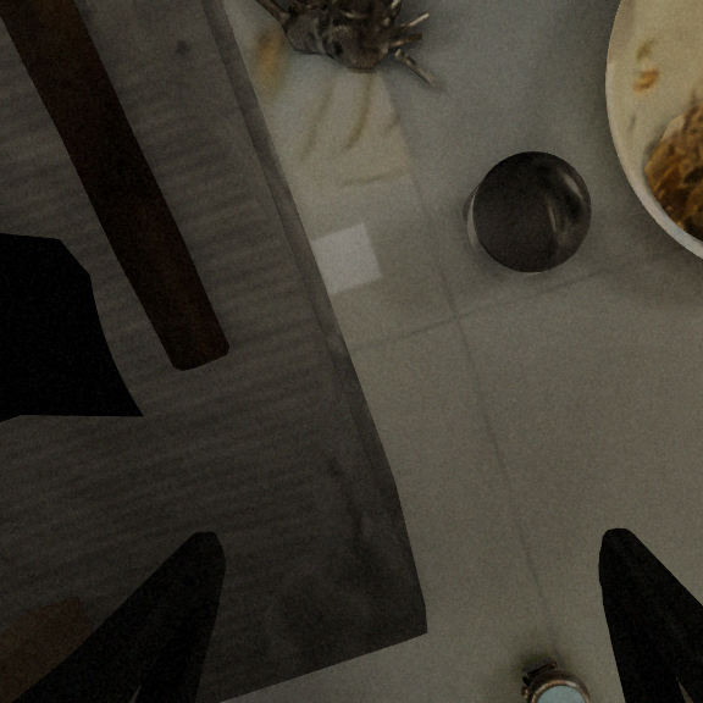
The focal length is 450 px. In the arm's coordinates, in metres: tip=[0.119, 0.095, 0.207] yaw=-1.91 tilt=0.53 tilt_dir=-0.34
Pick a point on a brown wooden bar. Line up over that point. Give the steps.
Brown wooden bar: pixel (82, 108)
Where the gripper would land: (409, 397)
Offset right in the picture ≈ -0.185 m
Offset up in the picture ≈ 0.171 m
Picture right, in the arm's axes = (cos(yaw), sin(yaw)) = (cos(-1.91), sin(-1.91)) = (-0.333, -0.943)
Picture up, in the arm's axes = (-sin(yaw), cos(yaw)) = (0.943, -0.333)
Move = offset right × picture right + offset up × picture up = -0.185 × (-0.333, -0.943) + 0.171 × (0.943, -0.333) = (0.223, 0.118) m
Goal = tip + move = (0.119, 0.095) + (0.223, 0.118) = (0.342, 0.213) m
Length of the move = √(0.223² + 0.118²) = 0.252 m
Lined up to begin with (within 0.02 m)? 0.252 ≥ 0.02, so no
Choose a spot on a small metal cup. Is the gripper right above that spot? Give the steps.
Small metal cup: pixel (543, 200)
Where the gripper would land: (409, 397)
Offset right in the picture ≈ 0.084 m
Offset up in the picture ≈ 0.128 m
Picture right, in the arm's axes = (cos(yaw), sin(yaw)) = (cos(-1.91), sin(-1.91)) = (-0.333, -0.943)
Picture up, in the arm's axes = (-sin(yaw), cos(yaw)) = (0.943, -0.333)
Move = offset right × picture right + offset up × picture up = 0.084 × (-0.333, -0.943) + 0.128 × (0.943, -0.333) = (0.093, -0.122) m
Goal = tip + move = (0.119, 0.095) + (0.093, -0.122) = (0.212, -0.027) m
Length of the move = √(0.093² + (-0.122)²) = 0.153 m
Lined up (within 0.02 m)? 0.153 ≥ 0.02, so no
